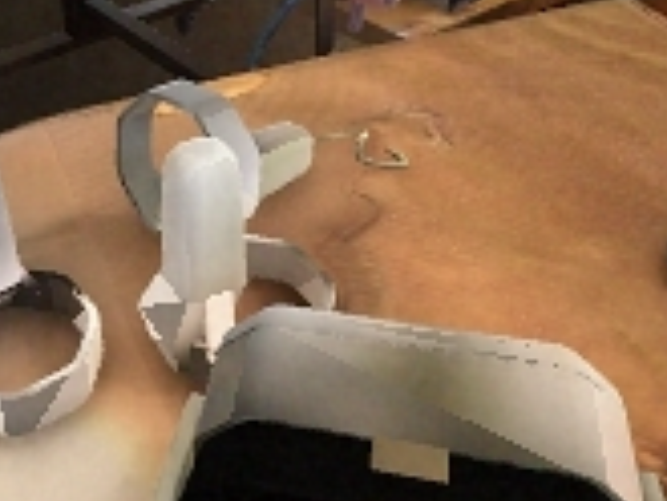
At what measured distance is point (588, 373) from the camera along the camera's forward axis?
0.396 meters

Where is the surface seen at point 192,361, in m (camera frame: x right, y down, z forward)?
(-0.071, 0.055, 0.471)

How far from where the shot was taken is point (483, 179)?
2.069ft

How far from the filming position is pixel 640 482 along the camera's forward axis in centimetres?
38.2

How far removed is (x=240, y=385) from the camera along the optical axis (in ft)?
1.232

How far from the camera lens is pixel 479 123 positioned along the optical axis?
2.233 ft

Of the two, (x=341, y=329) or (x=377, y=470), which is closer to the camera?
(x=377, y=470)

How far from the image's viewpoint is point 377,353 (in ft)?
1.280

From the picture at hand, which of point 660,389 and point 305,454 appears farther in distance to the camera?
point 660,389

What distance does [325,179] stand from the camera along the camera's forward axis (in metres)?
0.620

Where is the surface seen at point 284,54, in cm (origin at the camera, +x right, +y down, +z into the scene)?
(-12.0, -48.8, 231.9)

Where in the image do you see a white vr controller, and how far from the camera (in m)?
(187, 337), 0.460 m

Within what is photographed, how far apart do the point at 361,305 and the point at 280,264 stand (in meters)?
0.048

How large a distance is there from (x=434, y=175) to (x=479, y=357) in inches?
9.98

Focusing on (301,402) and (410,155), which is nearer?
(301,402)

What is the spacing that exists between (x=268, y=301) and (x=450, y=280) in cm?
10.2

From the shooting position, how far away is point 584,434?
37.0 cm

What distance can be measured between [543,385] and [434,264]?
187 millimetres
